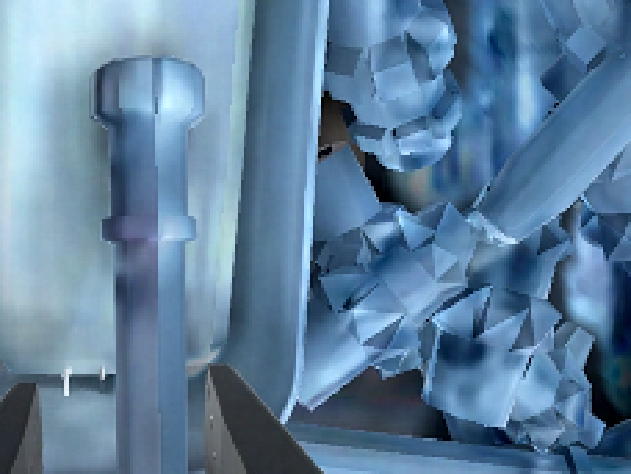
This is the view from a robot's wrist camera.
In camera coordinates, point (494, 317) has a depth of 6.0in.
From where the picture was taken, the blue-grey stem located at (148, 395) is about 4.9in away.
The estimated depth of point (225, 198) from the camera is 5.8in.
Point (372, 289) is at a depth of 5.9in.
